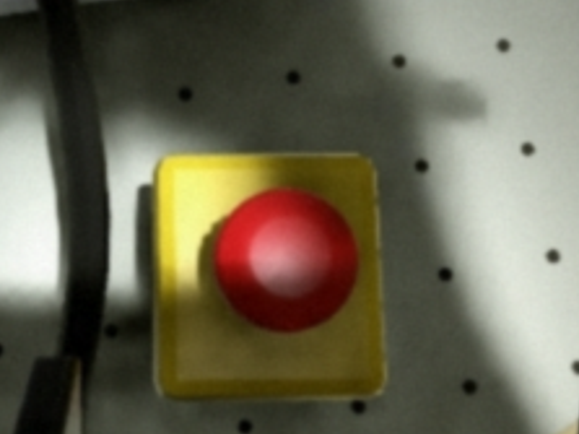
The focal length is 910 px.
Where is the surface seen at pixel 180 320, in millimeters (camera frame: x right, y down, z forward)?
(-32, 30, 258)

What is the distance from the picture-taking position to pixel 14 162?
1.035 ft

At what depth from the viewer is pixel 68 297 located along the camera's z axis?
0.845 feet

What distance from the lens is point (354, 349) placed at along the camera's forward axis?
0.27 meters

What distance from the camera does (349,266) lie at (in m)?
0.24

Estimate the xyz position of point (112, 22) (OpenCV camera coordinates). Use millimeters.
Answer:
(-66, -72, 331)

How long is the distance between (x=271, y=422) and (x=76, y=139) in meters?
0.12

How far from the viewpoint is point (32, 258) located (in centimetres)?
31.0

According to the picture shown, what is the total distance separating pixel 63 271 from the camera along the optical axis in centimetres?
31.1

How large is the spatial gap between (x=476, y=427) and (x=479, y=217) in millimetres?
75

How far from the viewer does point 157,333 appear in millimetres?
260

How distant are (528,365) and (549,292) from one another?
0.03 meters

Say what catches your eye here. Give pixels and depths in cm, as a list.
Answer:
- emergency stop button (281, 297): 23.0 cm

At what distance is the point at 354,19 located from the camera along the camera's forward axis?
347 mm
